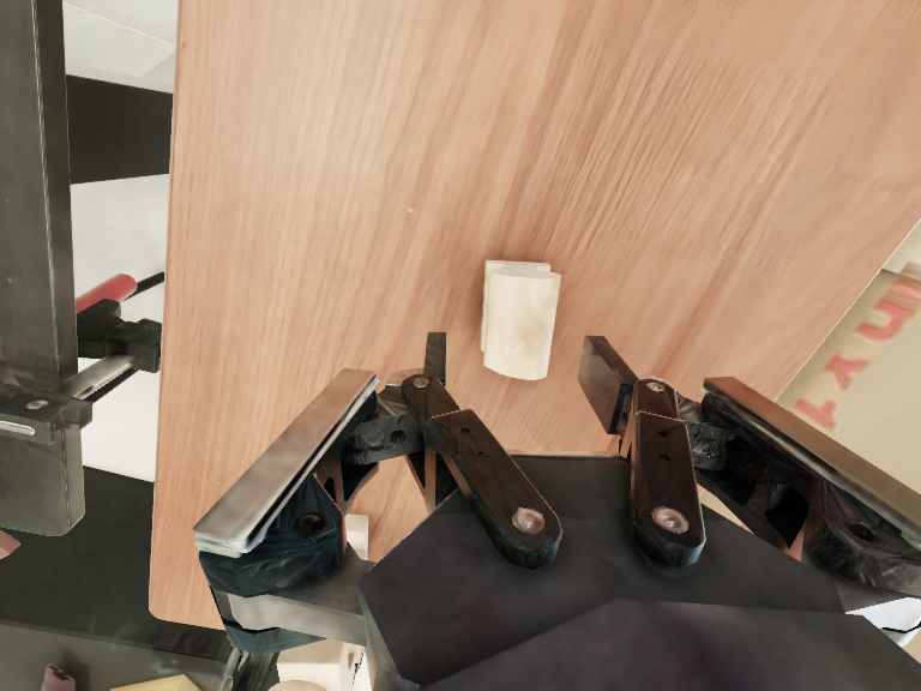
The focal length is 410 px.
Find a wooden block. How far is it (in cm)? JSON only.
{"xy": [522, 322], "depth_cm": 18.2}
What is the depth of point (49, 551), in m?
0.969
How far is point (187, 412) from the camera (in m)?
0.235
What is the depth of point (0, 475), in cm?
30.9
